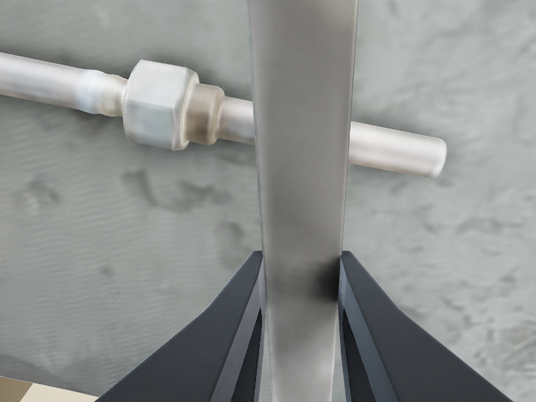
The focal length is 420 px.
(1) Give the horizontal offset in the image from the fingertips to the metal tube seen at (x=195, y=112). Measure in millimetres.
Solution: left 31 millimetres
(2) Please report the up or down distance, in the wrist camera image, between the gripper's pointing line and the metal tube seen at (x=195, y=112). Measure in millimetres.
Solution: up 33 millimetres
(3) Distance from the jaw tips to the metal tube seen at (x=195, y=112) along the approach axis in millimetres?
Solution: 28 millimetres
